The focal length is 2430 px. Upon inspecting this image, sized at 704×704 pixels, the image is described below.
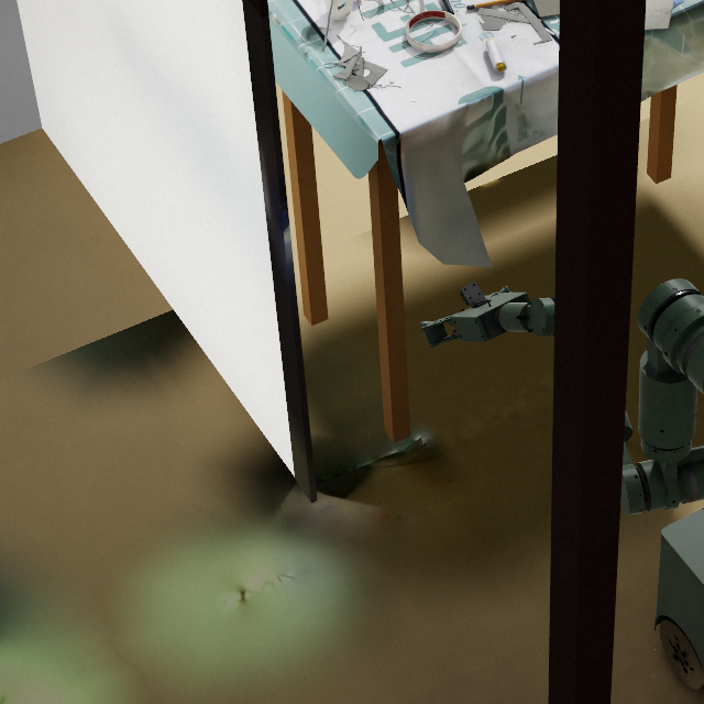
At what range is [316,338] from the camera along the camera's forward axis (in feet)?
14.953

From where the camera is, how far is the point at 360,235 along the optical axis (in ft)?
15.521

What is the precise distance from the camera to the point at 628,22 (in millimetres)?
2476

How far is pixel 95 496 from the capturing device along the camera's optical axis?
4.331m

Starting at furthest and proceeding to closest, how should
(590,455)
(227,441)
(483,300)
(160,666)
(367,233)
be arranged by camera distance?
(367,233)
(227,441)
(160,666)
(483,300)
(590,455)

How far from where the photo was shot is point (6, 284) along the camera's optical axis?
4693 millimetres

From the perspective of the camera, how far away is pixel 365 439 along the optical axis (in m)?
4.387

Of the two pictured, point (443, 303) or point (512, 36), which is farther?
point (443, 303)

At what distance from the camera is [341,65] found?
3832 mm

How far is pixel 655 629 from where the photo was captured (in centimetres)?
401.4

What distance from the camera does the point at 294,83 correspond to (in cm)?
395.4

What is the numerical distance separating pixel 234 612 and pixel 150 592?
155mm

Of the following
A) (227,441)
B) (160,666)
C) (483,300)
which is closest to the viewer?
(483,300)

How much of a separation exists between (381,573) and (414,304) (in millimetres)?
635

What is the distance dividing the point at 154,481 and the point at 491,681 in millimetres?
738

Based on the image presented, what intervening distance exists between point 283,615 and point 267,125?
0.931m

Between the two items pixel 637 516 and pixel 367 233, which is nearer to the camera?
pixel 637 516

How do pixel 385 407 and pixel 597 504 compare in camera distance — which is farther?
pixel 385 407

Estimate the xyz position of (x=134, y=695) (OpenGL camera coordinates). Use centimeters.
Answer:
(-36.2, -57.3, -404.3)

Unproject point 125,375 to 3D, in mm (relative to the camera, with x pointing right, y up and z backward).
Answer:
(-421, -44, -4519)

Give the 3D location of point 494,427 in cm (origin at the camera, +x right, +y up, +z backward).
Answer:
(25.8, -13.6, -439.1)

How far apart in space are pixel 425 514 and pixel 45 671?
2.347 feet

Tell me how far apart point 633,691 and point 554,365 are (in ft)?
3.989
